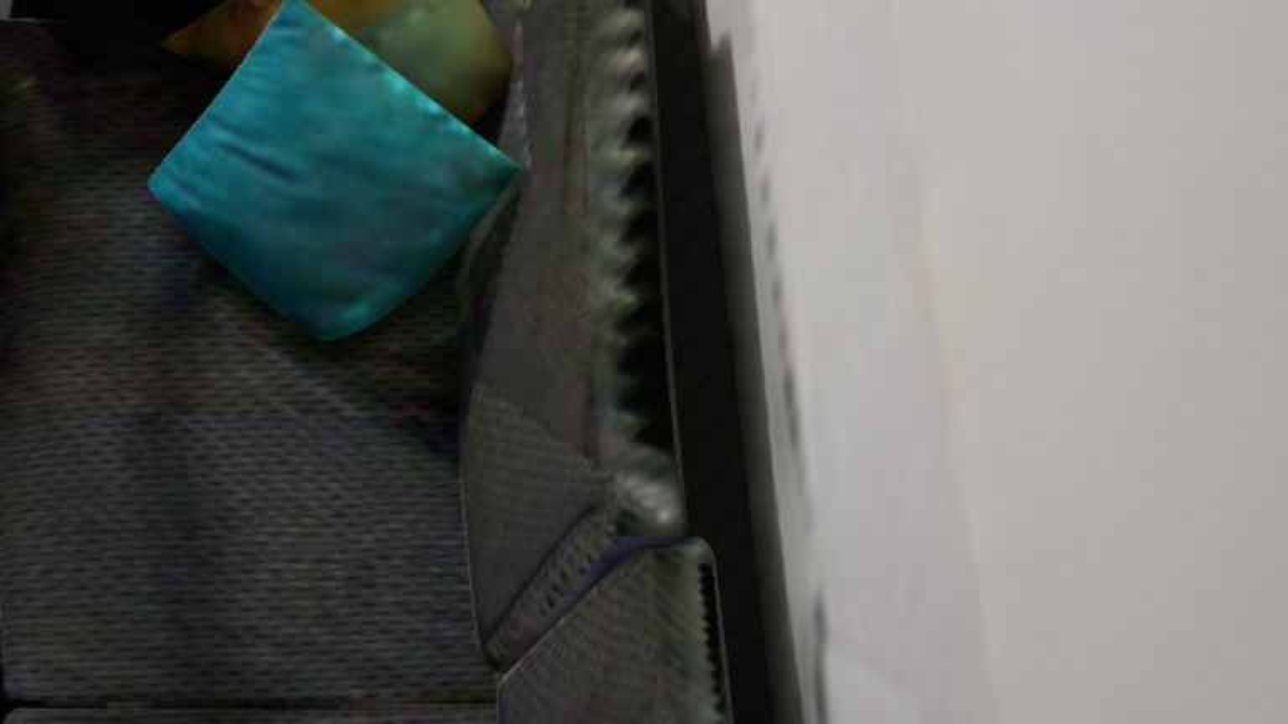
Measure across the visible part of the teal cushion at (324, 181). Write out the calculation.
Actual span ≈ 30.1 cm
Edges: (216, 98), (439, 269)
Span in pixels = √((439 - 216)² + (269 - 98)²) = 281 px
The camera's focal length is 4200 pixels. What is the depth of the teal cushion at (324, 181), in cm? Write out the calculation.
Depth = focal length · actual span / span in pixels = 4200 · 30.1 / 281 = 449.9 cm
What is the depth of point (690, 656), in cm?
415.7
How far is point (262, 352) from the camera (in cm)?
455.5
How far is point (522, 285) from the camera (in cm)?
445.5
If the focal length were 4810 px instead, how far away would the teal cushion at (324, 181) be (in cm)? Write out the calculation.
Depth = focal length · actual span / span in pixels = 4810 · 30.1 / 281 = 515.2 cm
